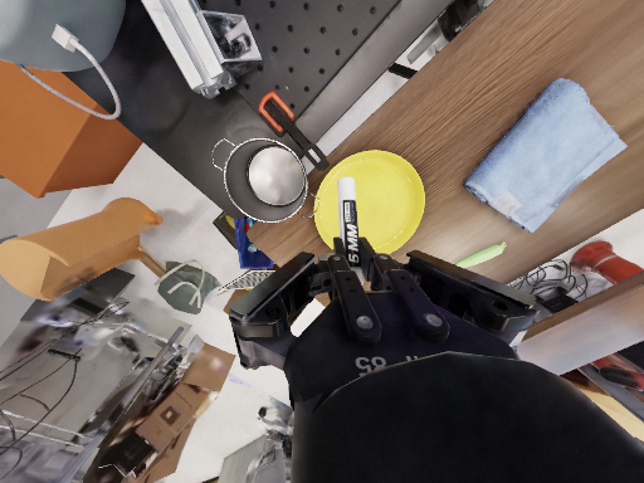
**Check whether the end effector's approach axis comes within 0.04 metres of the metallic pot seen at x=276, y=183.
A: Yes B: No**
B

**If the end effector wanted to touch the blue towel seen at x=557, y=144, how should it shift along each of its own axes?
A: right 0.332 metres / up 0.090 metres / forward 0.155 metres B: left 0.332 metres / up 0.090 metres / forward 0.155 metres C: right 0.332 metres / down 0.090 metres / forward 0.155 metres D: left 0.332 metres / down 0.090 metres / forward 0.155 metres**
A

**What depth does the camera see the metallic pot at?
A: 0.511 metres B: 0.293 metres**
B

